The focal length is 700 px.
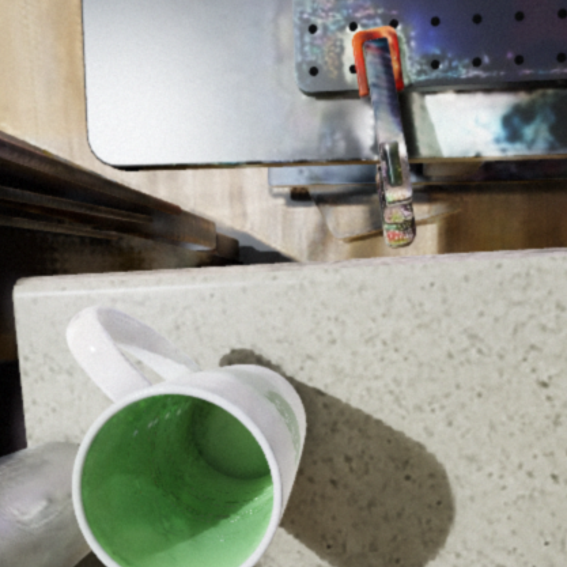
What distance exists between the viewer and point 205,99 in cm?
48.9

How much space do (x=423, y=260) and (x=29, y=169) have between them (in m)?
0.293

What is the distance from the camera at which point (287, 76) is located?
0.481 m

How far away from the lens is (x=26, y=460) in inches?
14.75

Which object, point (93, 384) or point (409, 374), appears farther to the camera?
point (93, 384)

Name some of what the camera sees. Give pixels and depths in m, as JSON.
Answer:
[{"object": "white mug", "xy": [201, 461], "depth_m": 0.408}]

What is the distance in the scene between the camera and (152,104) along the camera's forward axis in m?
0.494

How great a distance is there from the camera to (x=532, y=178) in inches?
43.88

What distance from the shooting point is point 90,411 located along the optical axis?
431 millimetres

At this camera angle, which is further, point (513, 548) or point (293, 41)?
point (293, 41)

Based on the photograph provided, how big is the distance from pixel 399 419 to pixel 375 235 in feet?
2.868

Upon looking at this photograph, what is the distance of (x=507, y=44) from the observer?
1.467 feet

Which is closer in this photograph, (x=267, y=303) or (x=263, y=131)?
(x=267, y=303)

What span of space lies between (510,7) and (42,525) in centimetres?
39.8

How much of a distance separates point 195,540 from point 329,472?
0.115 m

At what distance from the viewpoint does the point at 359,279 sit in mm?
409

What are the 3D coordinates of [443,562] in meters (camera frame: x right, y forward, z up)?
(0.096, 0.400, -0.167)

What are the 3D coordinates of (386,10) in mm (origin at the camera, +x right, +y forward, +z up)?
(65, 458, 168)
